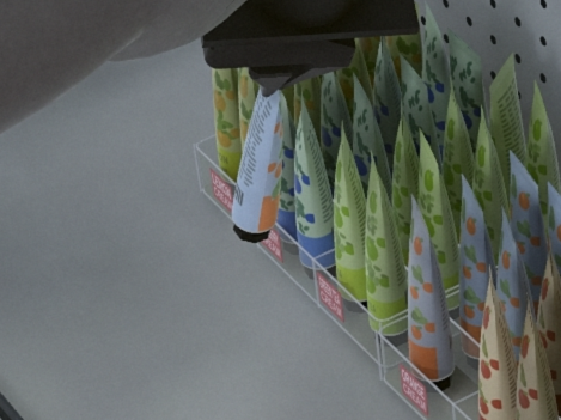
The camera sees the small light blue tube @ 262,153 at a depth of 4 feet.
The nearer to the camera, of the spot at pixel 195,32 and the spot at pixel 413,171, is the spot at pixel 195,32.
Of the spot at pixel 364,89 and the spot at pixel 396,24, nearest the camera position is the spot at pixel 396,24.
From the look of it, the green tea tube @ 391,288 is 5 feet from the camera.
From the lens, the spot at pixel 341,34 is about 4 feet away.
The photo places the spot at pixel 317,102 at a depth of 5 feet.
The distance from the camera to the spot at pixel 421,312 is 5 feet.
